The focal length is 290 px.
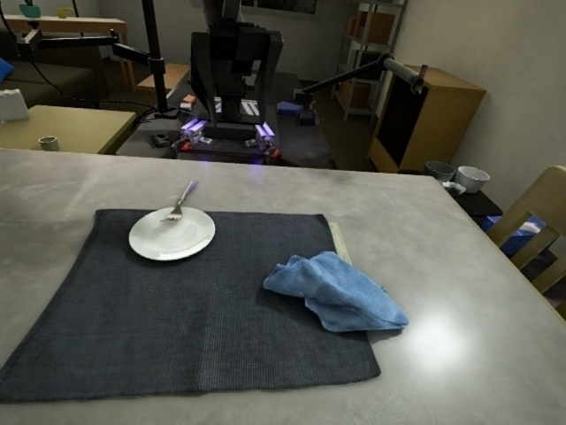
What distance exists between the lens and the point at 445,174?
1331 millimetres

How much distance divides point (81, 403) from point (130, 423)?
0.190 ft

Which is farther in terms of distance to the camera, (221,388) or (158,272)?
(158,272)

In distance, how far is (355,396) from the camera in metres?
0.336

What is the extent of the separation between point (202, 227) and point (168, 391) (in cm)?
26.9

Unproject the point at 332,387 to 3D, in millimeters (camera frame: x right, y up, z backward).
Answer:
(58, -204, -341)

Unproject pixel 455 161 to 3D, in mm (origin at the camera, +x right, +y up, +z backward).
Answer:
(1163, 342, -1963)

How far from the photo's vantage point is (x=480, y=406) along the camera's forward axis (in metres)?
0.341

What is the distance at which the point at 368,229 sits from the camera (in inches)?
23.10

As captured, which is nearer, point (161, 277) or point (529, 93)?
point (161, 277)

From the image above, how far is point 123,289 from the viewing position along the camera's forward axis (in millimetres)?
414

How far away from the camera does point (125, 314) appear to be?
15.08 inches

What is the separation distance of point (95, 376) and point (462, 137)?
7.112 ft

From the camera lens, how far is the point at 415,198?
2.305 ft

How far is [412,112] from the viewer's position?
1929 mm

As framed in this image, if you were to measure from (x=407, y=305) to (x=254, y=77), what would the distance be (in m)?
1.391

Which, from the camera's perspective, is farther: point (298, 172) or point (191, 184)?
point (298, 172)
